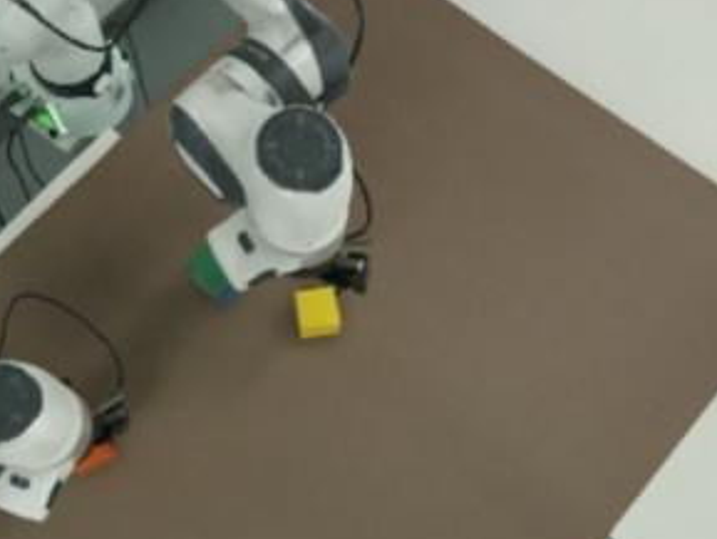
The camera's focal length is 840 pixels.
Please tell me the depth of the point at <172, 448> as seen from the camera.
~104.1 cm

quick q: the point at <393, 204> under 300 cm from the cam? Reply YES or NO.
YES

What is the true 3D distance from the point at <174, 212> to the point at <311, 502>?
~41.7 cm

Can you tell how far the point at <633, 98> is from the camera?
~124.7 cm

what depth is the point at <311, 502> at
~103.6 cm

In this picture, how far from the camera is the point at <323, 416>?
~106.8 cm

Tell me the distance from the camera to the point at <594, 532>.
~105.4 cm

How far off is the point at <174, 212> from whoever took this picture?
~112.9 cm

